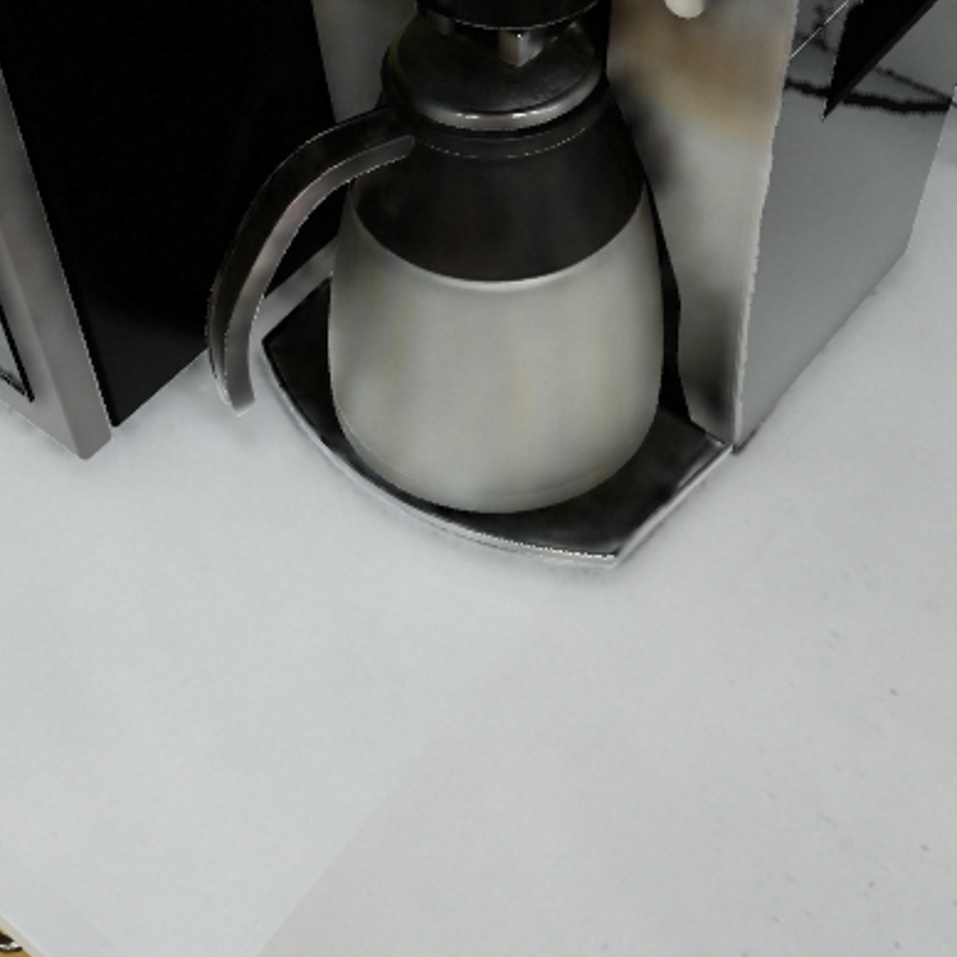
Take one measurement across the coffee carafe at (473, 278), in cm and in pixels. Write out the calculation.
Actual size ≈ 18.1 cm
Edges: (212, 288), (660, 272)
Apparent size = √((660 − 212)² + (288 − 272)²) = 448 px
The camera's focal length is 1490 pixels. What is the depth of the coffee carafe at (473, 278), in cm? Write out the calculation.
Distance = focal length × actual size ÷ apparent size = 1490 × 18.1 ÷ 448 = 60.2 cm
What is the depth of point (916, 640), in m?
0.606
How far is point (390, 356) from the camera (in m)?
0.609
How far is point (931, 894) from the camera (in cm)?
54.2
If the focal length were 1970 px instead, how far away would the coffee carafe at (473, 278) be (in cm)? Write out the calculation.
Distance = focal length × actual size ÷ apparent size = 1970 × 18.1 ÷ 448 = 79.6 cm
